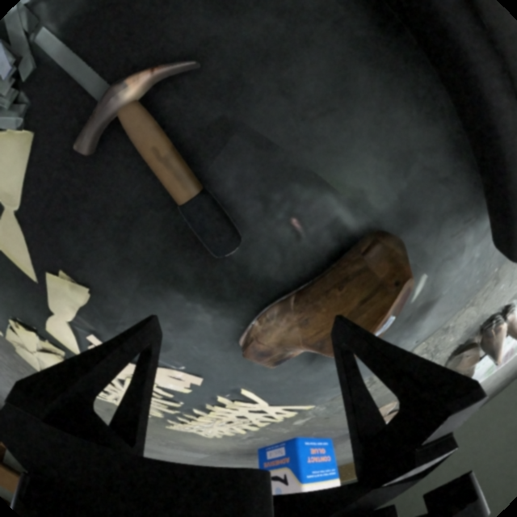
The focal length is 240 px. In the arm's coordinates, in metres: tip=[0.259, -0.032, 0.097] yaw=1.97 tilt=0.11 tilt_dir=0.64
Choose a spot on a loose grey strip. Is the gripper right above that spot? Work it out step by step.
Loose grey strip: pixel (72, 60)
Where the gripper would land: (243, 214)
Offset right in the picture ≈ -0.160 m
Offset up in the picture ≈ 0.171 m
Picture right, in the arm's axes = (cos(yaw), sin(yaw)) = (cos(1.97), sin(1.97)) = (-0.389, 0.921)
Picture up, in the arm's axes = (-sin(yaw), cos(yaw)) = (-0.921, -0.389)
Move = offset right × picture right + offset up × picture up = -0.160 × (-0.389, 0.921) + 0.171 × (-0.921, -0.389) = (-0.095, -0.214) m
Goal = tip + move = (0.259, -0.032) + (-0.095, -0.214) = (0.164, -0.246) m
Length of the move = √((-0.095)² + (-0.214)²) = 0.234 m
Lined up (within 0.02 m)? 0.234 ≥ 0.02, so no
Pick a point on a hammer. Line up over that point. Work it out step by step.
Hammer: pixel (125, 105)
Where the gripper would land: (243, 214)
Offset right in the picture ≈ -0.094 m
Offset up in the picture ≈ 0.108 m
Picture right, in the arm's axes = (cos(yaw), sin(yaw)) = (cos(1.97), sin(1.97)) = (-0.389, 0.921)
Picture up, in the arm's axes = (-sin(yaw), cos(yaw)) = (-0.921, -0.389)
Move = offset right × picture right + offset up × picture up = -0.094 × (-0.389, 0.921) + 0.108 × (-0.921, -0.389) = (-0.063, -0.129) m
Goal = tip + move = (0.259, -0.032) + (-0.063, -0.129) = (0.196, -0.161) m
Length of the move = √((-0.063)² + (-0.129)²) = 0.144 m
Lined up already (within 0.02 m)? 0.144 ≥ 0.02, so no
